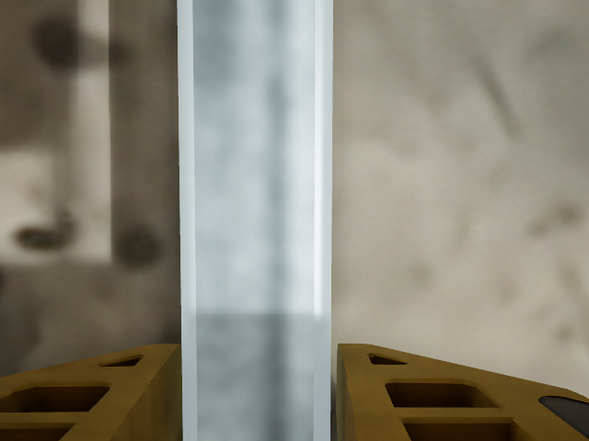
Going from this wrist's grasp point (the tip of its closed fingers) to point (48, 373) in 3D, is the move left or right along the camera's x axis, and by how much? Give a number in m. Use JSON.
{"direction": "left", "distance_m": 0.025}

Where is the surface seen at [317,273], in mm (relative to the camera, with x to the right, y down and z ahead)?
(3, 7, 75)

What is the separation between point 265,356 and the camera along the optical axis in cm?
7.6

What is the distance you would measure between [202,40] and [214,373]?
0.141 feet

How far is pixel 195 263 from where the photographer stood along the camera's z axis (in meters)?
0.075

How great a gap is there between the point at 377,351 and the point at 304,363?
12 mm

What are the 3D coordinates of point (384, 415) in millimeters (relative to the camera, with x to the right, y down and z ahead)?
(9, 19, 56)

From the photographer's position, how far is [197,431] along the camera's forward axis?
0.077 meters

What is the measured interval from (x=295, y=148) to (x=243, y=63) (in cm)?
1.3

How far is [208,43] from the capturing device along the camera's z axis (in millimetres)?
73

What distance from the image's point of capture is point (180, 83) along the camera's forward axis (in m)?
0.074

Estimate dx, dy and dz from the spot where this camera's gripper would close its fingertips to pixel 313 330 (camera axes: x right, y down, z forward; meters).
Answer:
(0.008, -0.009, -0.016)

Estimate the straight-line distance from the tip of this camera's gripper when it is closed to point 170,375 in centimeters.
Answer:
1.7

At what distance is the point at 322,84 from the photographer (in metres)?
0.073

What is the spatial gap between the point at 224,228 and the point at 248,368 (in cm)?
1.9

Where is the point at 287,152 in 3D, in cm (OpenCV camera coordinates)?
(-0.1, -0.9, 7.4)

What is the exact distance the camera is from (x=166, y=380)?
3.00 inches

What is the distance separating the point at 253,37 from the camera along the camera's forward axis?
0.239ft

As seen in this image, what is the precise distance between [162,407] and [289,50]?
0.048m

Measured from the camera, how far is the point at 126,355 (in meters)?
0.080

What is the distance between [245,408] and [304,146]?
35mm
